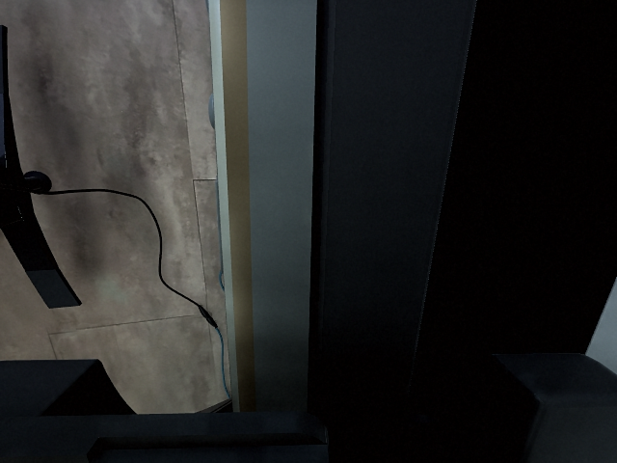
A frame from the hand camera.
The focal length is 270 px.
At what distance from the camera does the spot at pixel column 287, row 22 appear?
0.044 m
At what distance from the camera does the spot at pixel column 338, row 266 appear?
0.060 m
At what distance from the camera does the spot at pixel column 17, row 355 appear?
0.830 m
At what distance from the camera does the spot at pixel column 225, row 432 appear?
0.034 m
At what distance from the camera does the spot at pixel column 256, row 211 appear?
0.053 m
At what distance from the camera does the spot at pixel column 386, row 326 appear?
0.067 m
